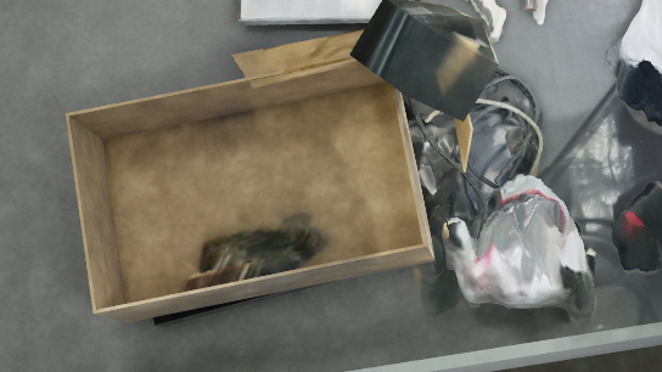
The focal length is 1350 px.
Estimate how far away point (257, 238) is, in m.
1.83
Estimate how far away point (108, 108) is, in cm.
173.2
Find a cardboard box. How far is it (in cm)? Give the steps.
Location: (194, 176)
Edges: (79, 208), (411, 142)
Size in pixels = √((411 - 79)² + (208 - 142)²) = 338 px
True size ≈ 44.4 cm
Depth = focal length · true size / size in pixels = 1350 · 44.4 / 338 = 177.3 cm
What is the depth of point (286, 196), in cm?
184.1
